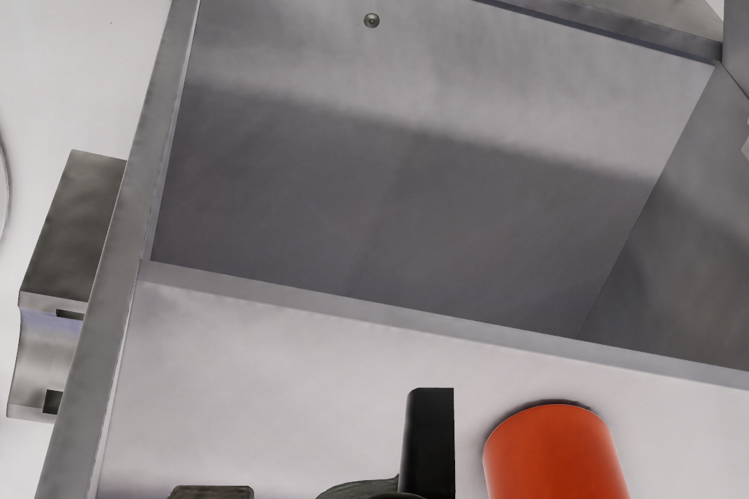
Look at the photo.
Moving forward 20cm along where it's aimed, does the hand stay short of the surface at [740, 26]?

yes

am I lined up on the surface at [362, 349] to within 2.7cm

no

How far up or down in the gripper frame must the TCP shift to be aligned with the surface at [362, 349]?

1.6cm down

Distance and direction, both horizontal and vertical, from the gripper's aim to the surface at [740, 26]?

10.1cm to the right, then 4.6cm up

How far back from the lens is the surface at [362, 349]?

roughly 24.6cm

